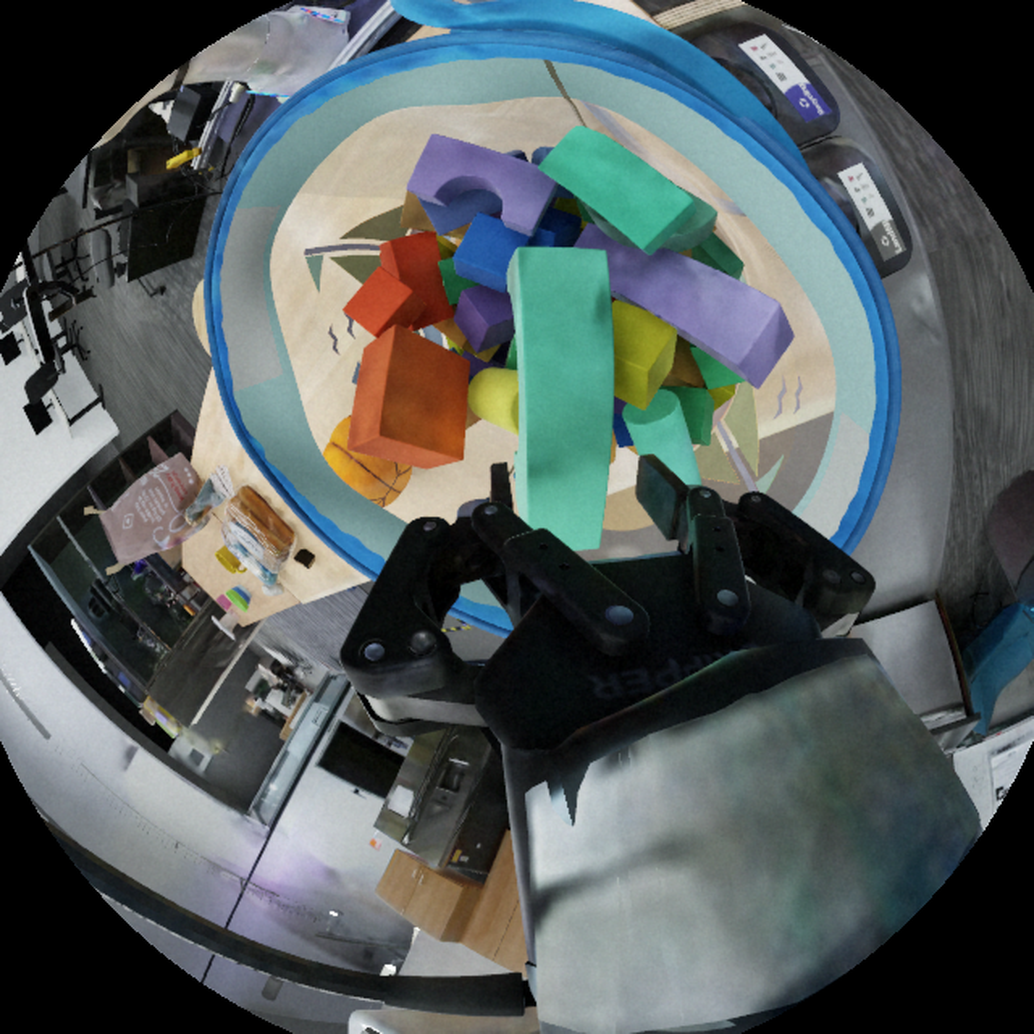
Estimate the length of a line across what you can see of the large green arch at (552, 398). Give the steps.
Actual size: about 4.1 cm
Edge pixels: (519, 400), (613, 396)
Size in the image = sqrt((613 - 519)^2 + (400 - 396)^2) = 94 px
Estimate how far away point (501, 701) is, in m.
0.064
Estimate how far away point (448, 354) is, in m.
0.241
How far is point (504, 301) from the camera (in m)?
0.242
